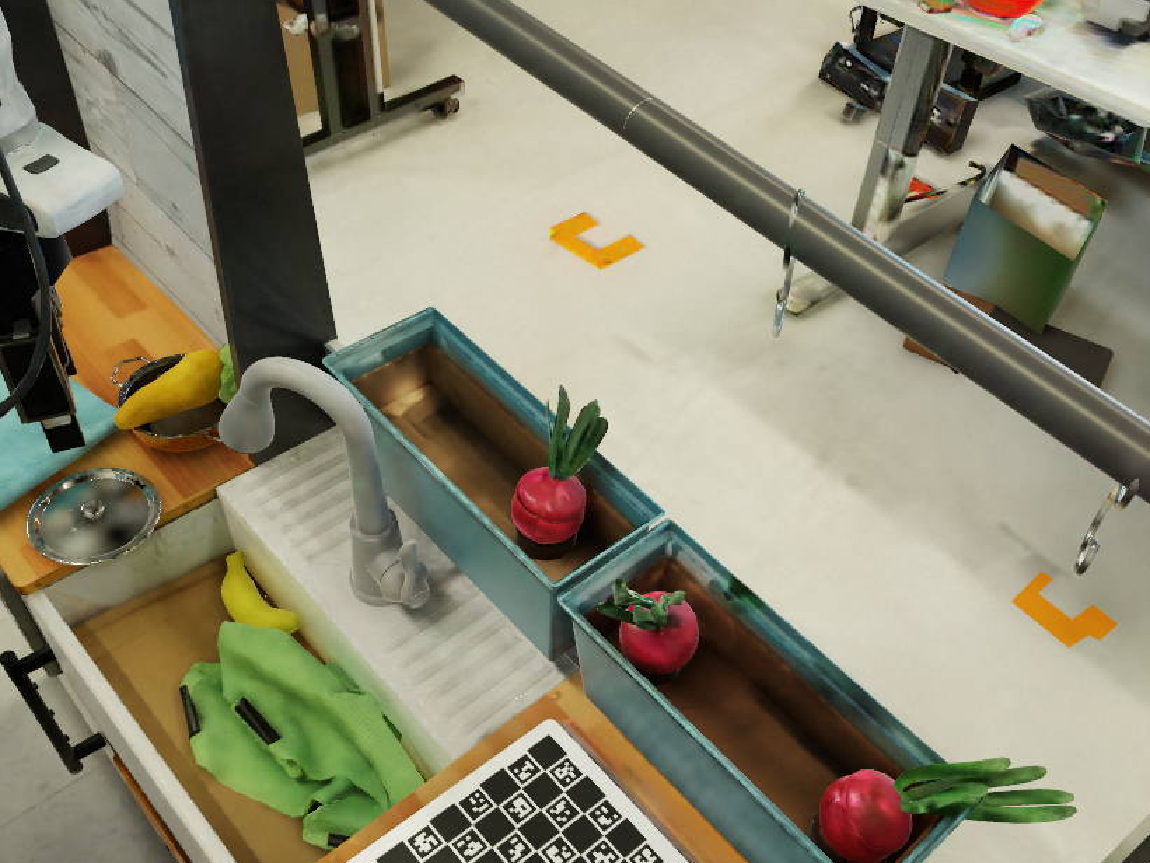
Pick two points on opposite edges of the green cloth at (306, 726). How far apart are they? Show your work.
Real size ≈ 11.9 cm
Endpoints: (256, 799), (344, 672)
Size in the image = √((344 − 256)² + (799 − 672)²) = 155 px
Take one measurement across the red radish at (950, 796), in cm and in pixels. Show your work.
Real size ≈ 13.0 cm
Endpoints: (821, 827), (1044, 775)
Size in the image = √((1044 − 821)² + (827 − 775)²) = 229 px
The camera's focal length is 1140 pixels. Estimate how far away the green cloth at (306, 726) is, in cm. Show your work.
Depth = focal length × real size ÷ size in the image = 1140 × 11.9 ÷ 155 = 87.5 cm
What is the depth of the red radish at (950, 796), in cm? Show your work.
Depth = focal length × real size ÷ size in the image = 1140 × 13.0 ÷ 229 = 64.7 cm
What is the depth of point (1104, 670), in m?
1.615
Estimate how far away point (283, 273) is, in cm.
85.4
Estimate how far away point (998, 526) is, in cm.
177.4
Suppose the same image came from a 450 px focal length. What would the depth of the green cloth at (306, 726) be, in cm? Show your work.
Depth = focal length × real size ÷ size in the image = 450 × 11.9 ÷ 155 = 34.5 cm
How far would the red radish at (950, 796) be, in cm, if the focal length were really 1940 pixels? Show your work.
Depth = focal length × real size ÷ size in the image = 1940 × 13.0 ÷ 229 = 110.1 cm
